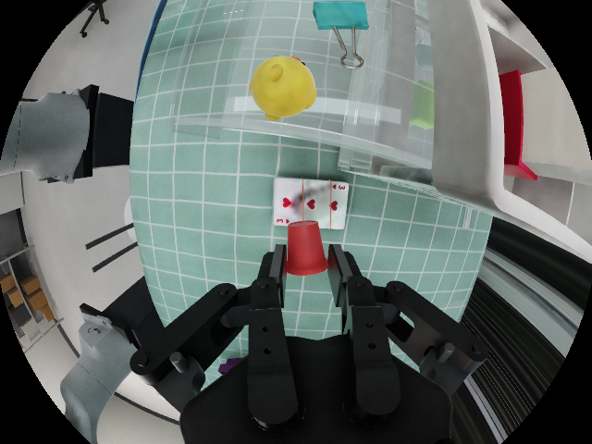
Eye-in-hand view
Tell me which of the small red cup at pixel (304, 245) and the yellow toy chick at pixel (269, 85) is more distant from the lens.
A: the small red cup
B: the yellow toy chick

A

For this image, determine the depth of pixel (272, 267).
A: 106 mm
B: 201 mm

A

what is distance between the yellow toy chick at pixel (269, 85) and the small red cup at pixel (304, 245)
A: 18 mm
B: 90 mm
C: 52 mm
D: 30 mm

B

